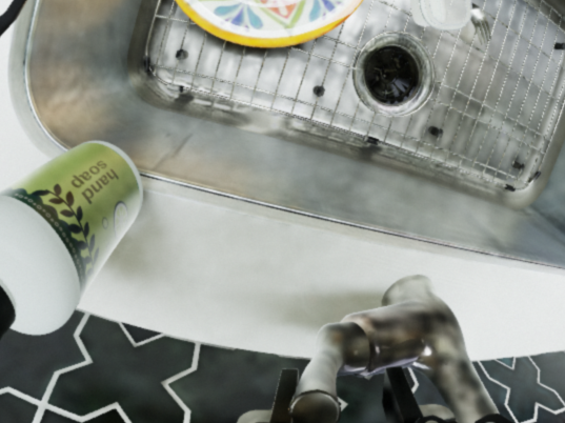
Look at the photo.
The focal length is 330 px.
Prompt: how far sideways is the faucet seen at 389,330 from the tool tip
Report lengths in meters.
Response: Right: 0.034 m.

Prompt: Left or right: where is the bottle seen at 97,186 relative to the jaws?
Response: Left.

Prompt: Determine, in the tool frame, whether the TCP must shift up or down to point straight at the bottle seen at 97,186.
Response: Up.

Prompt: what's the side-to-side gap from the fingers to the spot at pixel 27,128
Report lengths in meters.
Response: Left: 0.227 m.

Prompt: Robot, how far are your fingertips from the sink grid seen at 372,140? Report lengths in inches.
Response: Approximately 14.1 in.

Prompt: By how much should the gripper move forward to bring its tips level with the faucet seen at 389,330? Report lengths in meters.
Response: Approximately 0.062 m.

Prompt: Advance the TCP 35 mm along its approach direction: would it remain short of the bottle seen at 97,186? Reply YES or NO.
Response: NO.

